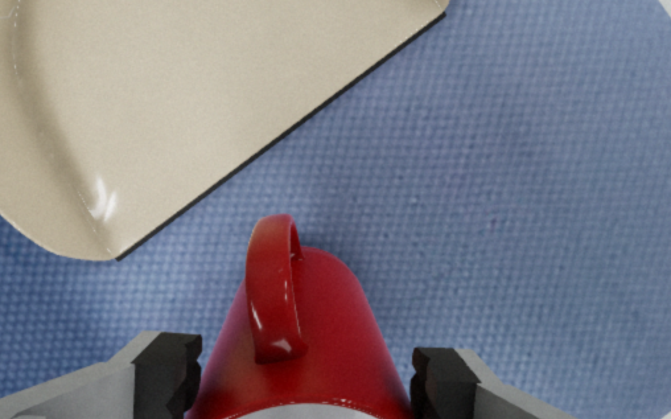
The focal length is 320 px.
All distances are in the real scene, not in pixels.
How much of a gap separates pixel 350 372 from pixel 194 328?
0.123 meters

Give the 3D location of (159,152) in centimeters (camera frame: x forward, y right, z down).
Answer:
(15.8, -9.0, -2.9)

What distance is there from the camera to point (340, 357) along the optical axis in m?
0.085

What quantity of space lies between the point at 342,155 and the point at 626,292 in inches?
6.71

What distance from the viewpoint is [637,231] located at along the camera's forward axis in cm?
18.2

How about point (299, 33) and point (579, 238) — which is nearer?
point (299, 33)

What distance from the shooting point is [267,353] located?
0.080m

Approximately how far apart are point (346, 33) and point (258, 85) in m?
0.052

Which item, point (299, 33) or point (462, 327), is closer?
point (299, 33)

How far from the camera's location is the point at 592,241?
181 millimetres

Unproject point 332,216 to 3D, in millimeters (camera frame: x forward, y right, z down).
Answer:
(171, -3, 3)

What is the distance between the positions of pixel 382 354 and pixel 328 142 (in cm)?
10.5

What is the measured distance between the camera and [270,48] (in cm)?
15.6

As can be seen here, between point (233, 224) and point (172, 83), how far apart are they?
0.077 meters

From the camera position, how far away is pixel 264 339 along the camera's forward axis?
0.256 ft

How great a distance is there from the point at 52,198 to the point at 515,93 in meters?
0.238

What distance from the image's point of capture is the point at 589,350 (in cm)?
18.7

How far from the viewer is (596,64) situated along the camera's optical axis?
172 millimetres

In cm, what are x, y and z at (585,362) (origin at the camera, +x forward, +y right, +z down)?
(18.8, 13.5, 8.3)

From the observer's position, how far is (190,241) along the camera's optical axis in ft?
0.550
